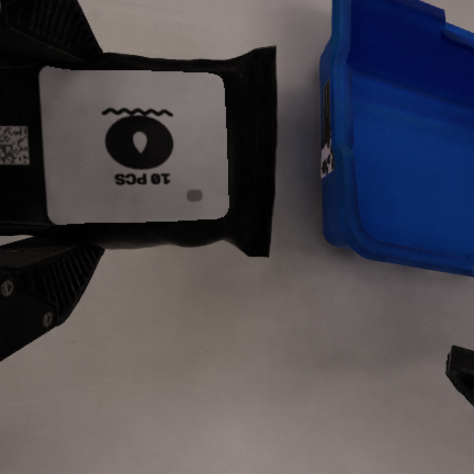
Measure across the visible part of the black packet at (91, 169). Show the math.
True size ≈ 6.7 cm
Edge pixels: (91, 243), (93, 55)
Size in pixels = √((93 - 91)² + (243 - 55)²) = 188 px
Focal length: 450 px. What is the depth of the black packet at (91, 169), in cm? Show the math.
Distance = focal length · true size / size in pixels = 450 · 6.7 / 188 = 16.0 cm
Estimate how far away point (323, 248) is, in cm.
38.8
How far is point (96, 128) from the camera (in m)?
0.156
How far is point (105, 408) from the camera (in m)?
0.291
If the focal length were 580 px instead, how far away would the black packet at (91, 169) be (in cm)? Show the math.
Distance = focal length · true size / size in pixels = 580 · 6.7 / 188 = 20.7 cm
